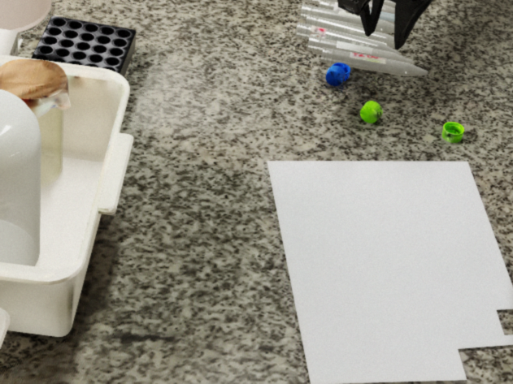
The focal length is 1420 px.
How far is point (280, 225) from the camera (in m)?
1.348
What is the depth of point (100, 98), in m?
1.353
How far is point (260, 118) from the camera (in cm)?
147.8
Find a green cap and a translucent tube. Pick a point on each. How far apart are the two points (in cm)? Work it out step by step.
Green cap: pixel (372, 110), depth ≈ 148.3 cm
Translucent tube: pixel (330, 53), depth ≈ 156.0 cm
Difference across the image ≈ 7.8 cm
Depth difference = 156.0 - 148.3 = 7.7 cm
Straight-line distance = √(difference across the image² + depth difference²) = √(7.8² + 7.7²) = 11.0 cm
